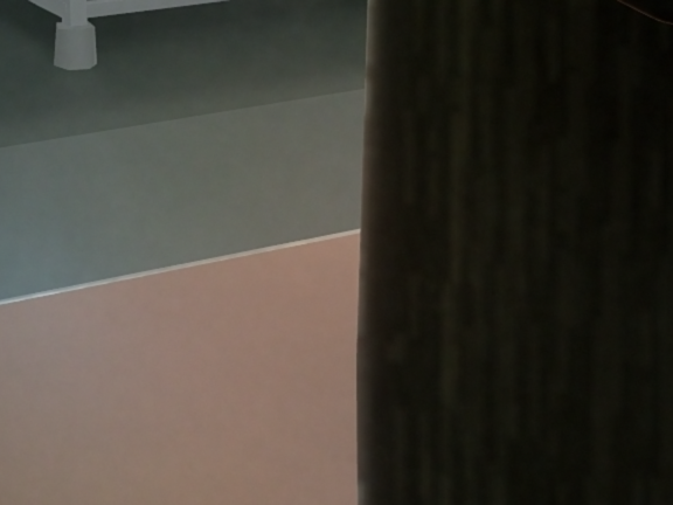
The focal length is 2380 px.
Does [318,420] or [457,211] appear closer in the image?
[457,211]

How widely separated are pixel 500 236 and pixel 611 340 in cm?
2.5

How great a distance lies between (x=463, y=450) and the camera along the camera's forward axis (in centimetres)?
40.6

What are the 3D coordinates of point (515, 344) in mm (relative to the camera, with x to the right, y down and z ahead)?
(30, 15, 395)

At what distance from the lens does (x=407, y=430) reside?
0.42 m

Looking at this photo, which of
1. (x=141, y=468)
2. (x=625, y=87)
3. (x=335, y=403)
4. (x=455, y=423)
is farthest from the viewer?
(x=335, y=403)

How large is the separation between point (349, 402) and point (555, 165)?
10.12 inches

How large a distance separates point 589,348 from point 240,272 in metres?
0.35

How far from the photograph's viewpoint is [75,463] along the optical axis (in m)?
0.59

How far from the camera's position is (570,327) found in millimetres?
391

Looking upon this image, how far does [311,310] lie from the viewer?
0.70 meters

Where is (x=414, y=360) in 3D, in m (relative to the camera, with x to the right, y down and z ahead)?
(0.013, 0.019, 0.411)

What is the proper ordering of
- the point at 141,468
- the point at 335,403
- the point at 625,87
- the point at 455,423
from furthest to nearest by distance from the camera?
the point at 335,403
the point at 141,468
the point at 455,423
the point at 625,87

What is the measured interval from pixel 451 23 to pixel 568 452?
0.243 feet

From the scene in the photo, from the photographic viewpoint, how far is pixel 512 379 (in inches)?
15.64

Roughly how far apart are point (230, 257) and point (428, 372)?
34.1 cm

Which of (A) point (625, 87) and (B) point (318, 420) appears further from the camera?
(B) point (318, 420)

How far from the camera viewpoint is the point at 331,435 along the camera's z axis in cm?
61.2

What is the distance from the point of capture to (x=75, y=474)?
588 mm

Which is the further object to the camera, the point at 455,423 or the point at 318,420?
the point at 318,420

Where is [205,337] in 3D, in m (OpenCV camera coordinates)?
(-0.038, 0.024, 0.679)

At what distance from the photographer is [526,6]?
0.38 m
